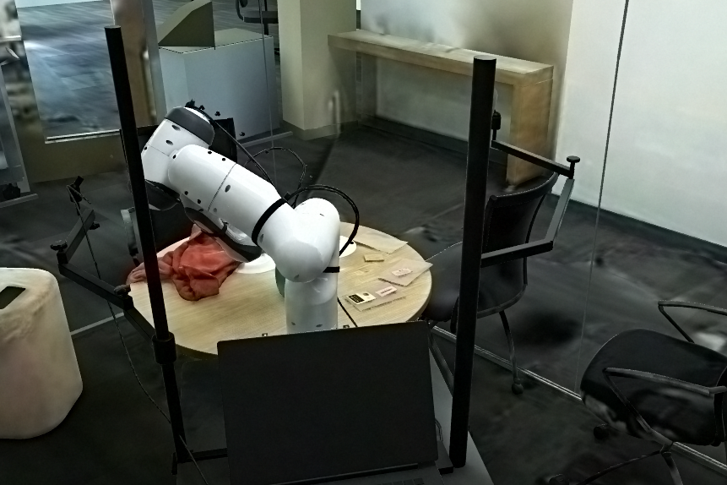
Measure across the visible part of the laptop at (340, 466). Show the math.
True span ~ 35.4 cm
Endpoints: (230, 481), (438, 454)
Apparent span = sqrt((438 - 230)**2 + (481 - 454)**2) = 210 px
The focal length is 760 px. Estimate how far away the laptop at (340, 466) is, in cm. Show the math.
Distance = focal length * true span / apparent span = 760 * 35.4 / 210 = 128.1 cm
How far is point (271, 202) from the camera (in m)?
1.462
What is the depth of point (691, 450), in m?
2.767
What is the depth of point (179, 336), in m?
2.038
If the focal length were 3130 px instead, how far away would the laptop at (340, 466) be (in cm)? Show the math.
Distance = focal length * true span / apparent span = 3130 * 35.4 / 210 = 527.6 cm
